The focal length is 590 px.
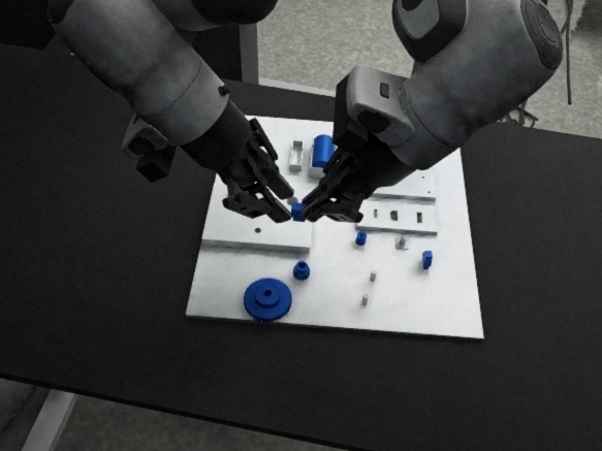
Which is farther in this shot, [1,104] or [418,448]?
[1,104]

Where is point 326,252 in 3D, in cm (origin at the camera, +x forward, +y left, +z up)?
(82.1, -3.6, -3.8)

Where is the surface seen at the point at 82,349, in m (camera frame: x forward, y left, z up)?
(0.728, 0.271, -0.153)

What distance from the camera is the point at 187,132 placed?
0.595 m

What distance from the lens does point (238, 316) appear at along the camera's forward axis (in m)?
0.755

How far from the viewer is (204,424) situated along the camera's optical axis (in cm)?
148.3

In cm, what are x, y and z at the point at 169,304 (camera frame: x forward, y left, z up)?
(77.0, 17.2, -10.4)

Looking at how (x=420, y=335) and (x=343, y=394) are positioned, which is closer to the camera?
(x=343, y=394)

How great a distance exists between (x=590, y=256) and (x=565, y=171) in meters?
0.167

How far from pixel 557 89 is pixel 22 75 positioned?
202.1cm

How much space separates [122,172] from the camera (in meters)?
0.910

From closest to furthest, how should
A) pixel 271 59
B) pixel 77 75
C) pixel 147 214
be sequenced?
pixel 147 214, pixel 77 75, pixel 271 59

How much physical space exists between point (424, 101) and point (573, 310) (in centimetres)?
40.6

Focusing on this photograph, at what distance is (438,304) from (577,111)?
182.1 centimetres

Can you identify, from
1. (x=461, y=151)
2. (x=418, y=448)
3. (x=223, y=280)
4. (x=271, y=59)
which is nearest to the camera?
(x=418, y=448)

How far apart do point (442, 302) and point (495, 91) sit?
33.8 centimetres

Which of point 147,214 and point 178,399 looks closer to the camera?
point 178,399

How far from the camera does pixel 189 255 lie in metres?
0.819

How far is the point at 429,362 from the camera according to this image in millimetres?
730

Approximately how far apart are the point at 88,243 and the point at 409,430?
49.8 centimetres

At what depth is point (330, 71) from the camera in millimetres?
2366

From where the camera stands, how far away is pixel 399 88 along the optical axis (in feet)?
1.944

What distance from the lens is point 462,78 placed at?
1.738 ft
